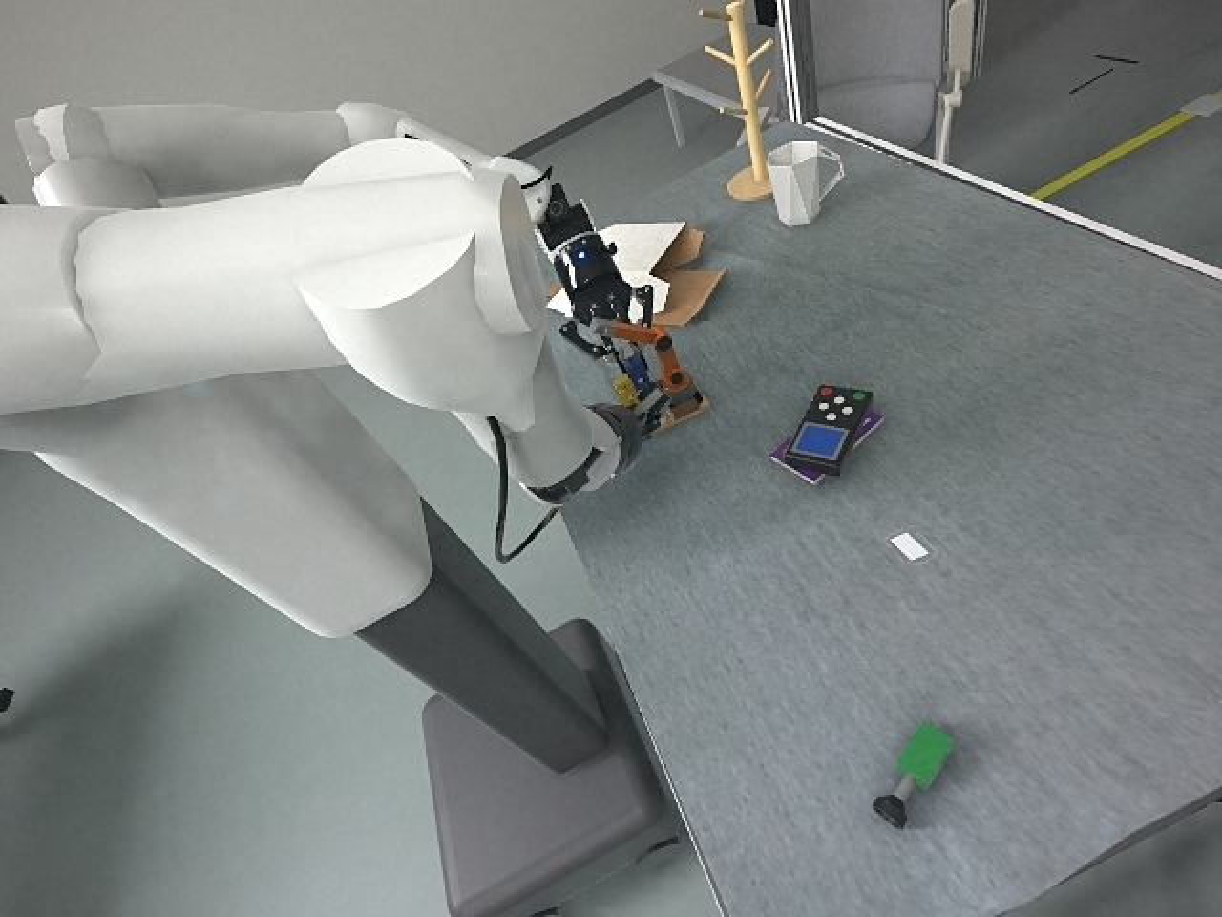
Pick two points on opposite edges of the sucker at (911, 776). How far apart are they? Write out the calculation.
Real size ≈ 7.4 cm
Edge pixels: (886, 819), (939, 731)
Size in the image = sqrt((939 - 886)^2 + (819 - 731)^2) = 103 px
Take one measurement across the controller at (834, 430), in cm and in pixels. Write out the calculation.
Real size ≈ 6.1 cm
Edge pixels: (804, 417), (855, 440)
Size in the image = sqrt((855 - 804)^2 + (440 - 417)^2) = 56 px
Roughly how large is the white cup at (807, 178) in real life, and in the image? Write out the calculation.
Real size ≈ 11.2 cm
Edge pixels: (799, 141), (816, 215)
Size in the image = sqrt((816 - 799)^2 + (215 - 141)^2) = 76 px
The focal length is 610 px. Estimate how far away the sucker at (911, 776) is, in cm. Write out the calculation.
Distance from the camera = focal length * real size / size in the image = 610 * 7.4 / 103 = 43.8 cm
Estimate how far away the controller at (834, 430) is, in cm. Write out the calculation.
Distance from the camera = focal length * real size / size in the image = 610 * 6.1 / 56 = 66.4 cm
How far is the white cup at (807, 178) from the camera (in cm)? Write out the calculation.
Distance from the camera = focal length * real size / size in the image = 610 * 11.2 / 76 = 89.9 cm
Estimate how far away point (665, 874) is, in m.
1.241
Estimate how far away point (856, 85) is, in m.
1.761
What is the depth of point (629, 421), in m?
0.570
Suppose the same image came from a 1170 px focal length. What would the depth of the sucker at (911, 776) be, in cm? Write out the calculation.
Distance from the camera = focal length * real size / size in the image = 1170 * 7.4 / 103 = 84.1 cm
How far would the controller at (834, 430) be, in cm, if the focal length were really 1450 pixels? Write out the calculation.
Distance from the camera = focal length * real size / size in the image = 1450 * 6.1 / 56 = 157.9 cm
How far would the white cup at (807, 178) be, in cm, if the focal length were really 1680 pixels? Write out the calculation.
Distance from the camera = focal length * real size / size in the image = 1680 * 11.2 / 76 = 247.6 cm
